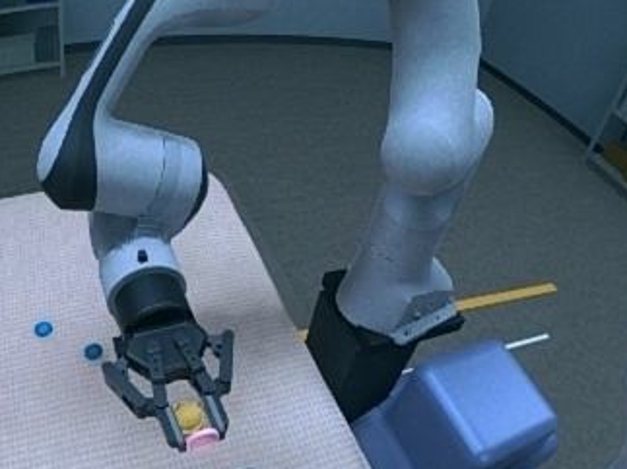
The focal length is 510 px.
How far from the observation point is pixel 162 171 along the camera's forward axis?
1.610ft

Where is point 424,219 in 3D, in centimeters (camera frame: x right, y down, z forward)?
(15.1, -2.2, 69.5)

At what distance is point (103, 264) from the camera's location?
1.651ft

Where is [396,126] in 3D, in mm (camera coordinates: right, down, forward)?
(95, -125, 577)

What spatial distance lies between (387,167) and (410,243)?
0.506 feet

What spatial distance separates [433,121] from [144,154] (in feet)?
1.021

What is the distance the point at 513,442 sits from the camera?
684 mm

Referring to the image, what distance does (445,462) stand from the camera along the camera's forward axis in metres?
0.714

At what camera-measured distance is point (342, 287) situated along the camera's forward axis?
845 mm

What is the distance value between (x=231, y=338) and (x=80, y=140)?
236mm

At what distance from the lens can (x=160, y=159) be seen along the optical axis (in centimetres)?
48.9

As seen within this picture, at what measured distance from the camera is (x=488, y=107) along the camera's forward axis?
673 mm

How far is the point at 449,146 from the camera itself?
1.821 ft

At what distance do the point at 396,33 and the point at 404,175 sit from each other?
0.580 feet

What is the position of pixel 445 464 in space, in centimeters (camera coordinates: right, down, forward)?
(20.7, 34.9, 71.5)

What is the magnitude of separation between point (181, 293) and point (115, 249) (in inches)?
3.41

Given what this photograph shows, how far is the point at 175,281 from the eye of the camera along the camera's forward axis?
501mm

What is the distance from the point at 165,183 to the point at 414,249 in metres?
0.373
